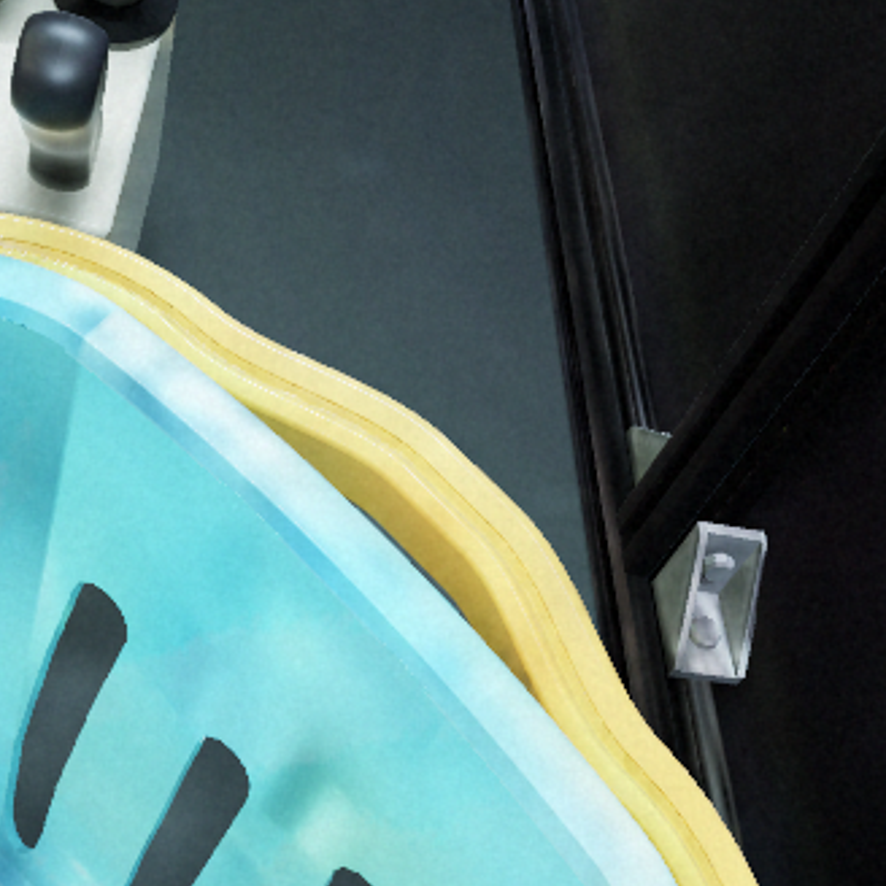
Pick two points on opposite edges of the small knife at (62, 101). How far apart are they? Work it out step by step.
True span: about 1.3 cm
Edge pixels: (11, 101), (102, 101)
Span in the image = 102 - 11 = 91 px
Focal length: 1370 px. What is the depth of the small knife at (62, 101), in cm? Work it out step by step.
Distance from the camera = focal length * true span / span in the image = 1370 * 1.3 / 91 = 19.6 cm
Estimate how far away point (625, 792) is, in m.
0.190
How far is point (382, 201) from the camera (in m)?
0.453
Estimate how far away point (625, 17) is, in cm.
50.6
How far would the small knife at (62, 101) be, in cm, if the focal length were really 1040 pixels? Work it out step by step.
Distance from the camera = focal length * true span / span in the image = 1040 * 1.3 / 91 = 14.9 cm
